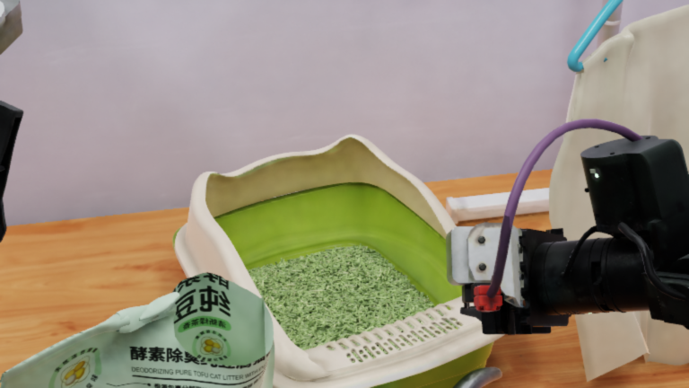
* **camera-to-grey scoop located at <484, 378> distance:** 3.4 feet
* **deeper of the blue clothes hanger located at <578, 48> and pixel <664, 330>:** pixel <664, 330>
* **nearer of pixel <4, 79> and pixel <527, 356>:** pixel <527, 356>
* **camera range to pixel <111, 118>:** 4.5 feet
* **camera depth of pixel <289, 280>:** 4.1 feet
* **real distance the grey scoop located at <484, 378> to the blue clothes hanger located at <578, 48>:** 1.1 feet
